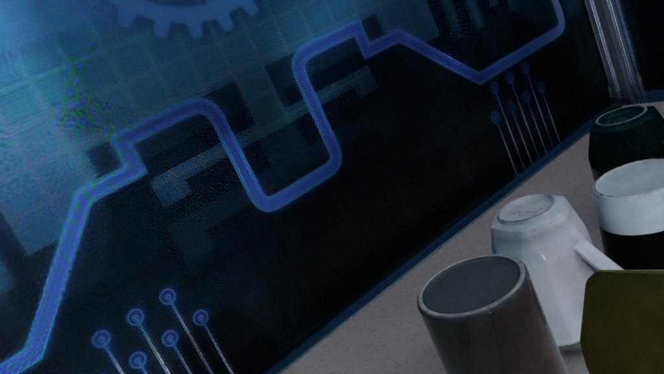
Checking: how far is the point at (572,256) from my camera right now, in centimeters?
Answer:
Approximately 43.8 cm
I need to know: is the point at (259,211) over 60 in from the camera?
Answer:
Nope
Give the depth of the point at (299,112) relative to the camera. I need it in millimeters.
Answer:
Approximately 676 mm
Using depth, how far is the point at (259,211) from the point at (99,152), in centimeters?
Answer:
Approximately 17.9 cm
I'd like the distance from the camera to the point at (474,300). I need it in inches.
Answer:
Approximately 14.7 in
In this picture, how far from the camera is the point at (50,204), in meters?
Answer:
Approximately 0.540 m
